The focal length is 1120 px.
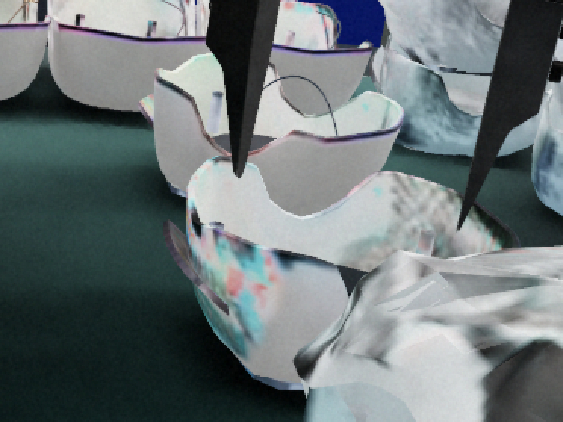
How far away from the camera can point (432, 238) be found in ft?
1.061

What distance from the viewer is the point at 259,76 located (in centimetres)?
29.3

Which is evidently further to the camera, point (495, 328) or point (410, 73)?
point (410, 73)

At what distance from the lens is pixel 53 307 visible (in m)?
0.304

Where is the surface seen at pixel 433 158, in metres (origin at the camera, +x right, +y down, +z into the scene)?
(0.064, -0.022, 0.481)

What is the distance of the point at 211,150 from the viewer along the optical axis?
1.228ft

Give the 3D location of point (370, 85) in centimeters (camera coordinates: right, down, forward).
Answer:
(4.5, -6.4, 57.6)

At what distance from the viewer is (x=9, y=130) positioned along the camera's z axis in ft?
1.411

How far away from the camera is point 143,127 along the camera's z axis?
1.504 ft

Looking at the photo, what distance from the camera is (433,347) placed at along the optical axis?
0.185 metres

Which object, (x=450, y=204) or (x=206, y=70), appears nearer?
(x=450, y=204)

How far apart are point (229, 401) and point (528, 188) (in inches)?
8.93

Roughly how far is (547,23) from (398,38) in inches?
8.55

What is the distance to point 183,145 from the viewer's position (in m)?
0.379

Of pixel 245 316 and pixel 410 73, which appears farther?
pixel 410 73

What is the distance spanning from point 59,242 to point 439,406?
0.186 m

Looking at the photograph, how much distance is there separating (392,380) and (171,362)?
0.350 feet

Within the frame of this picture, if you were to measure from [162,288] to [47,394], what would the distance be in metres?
0.069

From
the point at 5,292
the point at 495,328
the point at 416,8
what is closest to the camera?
the point at 495,328

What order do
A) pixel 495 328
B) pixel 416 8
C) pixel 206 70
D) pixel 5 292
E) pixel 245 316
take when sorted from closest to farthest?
pixel 495 328, pixel 245 316, pixel 5 292, pixel 206 70, pixel 416 8

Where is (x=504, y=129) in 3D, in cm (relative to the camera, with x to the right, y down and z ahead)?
(5.2, -1.9, 26.9)

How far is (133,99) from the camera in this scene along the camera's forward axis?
17.99 inches
